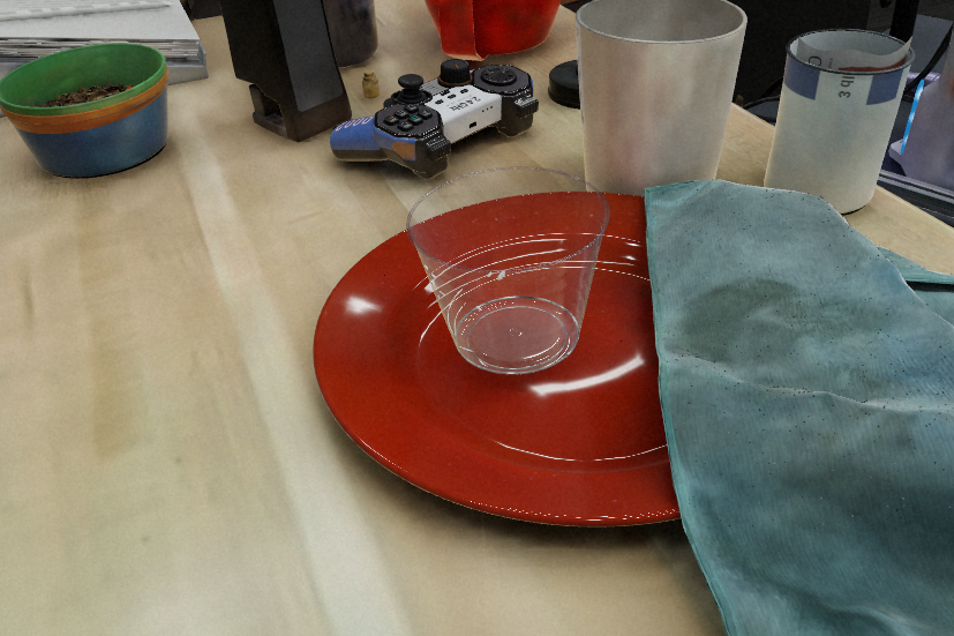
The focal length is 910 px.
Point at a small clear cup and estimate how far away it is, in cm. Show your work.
Location: (472, 255)
Opposite edges: (470, 364), (522, 166)
Span in the image = sqrt((522 - 470)^2 + (364 - 166)^2) = 205 px
Actual span: about 10.1 cm
Depth = focal length * actual span / span in the image = 910 * 10.1 / 205 = 44.8 cm
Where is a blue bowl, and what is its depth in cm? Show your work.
Location: (90, 151)
Opposite edges: (33, 157), (168, 122)
Span in the image = sqrt((168 - 33)^2 + (157 - 122)^2) = 139 px
Actual span: about 9.8 cm
Depth = focal length * actual span / span in the image = 910 * 9.8 / 139 = 64.2 cm
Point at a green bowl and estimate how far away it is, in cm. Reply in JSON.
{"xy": [141, 75], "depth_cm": 71.7}
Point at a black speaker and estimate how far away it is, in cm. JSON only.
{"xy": [303, 73], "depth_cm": 67.7}
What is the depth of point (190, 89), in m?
0.80
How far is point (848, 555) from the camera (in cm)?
32.8
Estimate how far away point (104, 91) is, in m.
0.71
